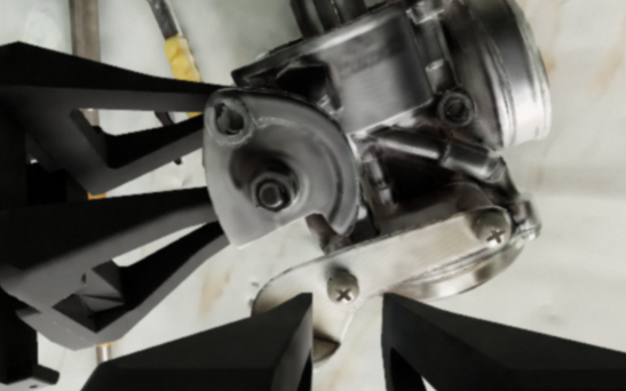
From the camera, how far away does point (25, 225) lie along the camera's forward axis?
0.137m

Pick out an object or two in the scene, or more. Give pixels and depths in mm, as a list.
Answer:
- spanner (190, 70): 237 mm

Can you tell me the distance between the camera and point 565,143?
0.199m

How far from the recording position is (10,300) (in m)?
0.179

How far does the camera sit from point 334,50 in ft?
0.465

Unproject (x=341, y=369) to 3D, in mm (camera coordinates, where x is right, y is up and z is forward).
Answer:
(14, -84, 256)

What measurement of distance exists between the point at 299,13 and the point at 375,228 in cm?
7.0

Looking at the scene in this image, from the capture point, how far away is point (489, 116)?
0.517 ft

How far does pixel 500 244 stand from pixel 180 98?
0.110 m

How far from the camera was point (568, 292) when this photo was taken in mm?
212

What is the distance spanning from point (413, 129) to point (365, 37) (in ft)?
0.117

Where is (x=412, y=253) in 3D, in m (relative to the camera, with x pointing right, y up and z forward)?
(0.027, -0.015, 0.143)

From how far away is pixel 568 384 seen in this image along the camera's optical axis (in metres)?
0.050

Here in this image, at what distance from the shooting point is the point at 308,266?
0.144 metres

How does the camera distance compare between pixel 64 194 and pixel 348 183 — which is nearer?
pixel 348 183

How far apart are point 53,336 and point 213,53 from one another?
13.3 cm

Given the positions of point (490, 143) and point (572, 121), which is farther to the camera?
point (572, 121)

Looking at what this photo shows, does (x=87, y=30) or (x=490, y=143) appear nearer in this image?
(x=490, y=143)
